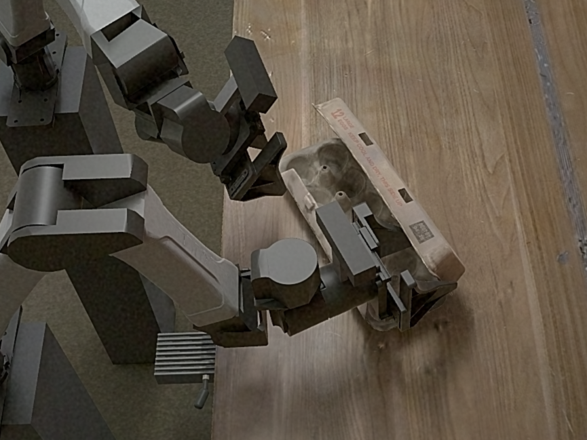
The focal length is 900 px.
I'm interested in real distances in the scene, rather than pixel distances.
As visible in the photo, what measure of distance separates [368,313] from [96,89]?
651mm

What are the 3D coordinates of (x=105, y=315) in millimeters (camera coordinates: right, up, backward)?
(-396, -201, -1874)

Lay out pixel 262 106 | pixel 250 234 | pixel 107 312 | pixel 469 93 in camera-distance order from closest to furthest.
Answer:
pixel 262 106 < pixel 250 234 < pixel 469 93 < pixel 107 312

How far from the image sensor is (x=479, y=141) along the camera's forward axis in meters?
1.278

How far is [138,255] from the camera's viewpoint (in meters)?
0.857

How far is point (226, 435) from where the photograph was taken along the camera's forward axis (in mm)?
1046

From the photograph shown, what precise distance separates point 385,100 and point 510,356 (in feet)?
1.433

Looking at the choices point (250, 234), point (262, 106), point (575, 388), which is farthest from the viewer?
point (250, 234)

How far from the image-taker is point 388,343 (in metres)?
1.104

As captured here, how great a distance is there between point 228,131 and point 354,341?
331mm

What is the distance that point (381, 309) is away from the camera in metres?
1.009

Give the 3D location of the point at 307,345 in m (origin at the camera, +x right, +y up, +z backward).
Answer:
(0.018, -0.155, -1.108)

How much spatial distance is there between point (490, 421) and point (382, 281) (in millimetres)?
228

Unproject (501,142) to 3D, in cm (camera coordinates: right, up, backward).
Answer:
(29.1, 10.8, -127.4)

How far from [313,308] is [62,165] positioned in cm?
31.0

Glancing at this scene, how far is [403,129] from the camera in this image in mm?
1298

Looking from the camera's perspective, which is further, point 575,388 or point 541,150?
point 541,150

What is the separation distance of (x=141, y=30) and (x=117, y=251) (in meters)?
0.256

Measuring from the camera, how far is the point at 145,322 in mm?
1900

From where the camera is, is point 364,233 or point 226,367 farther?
point 226,367

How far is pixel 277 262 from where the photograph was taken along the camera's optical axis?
3.024ft

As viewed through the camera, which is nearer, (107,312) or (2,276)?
(2,276)

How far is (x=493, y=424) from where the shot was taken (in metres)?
1.038
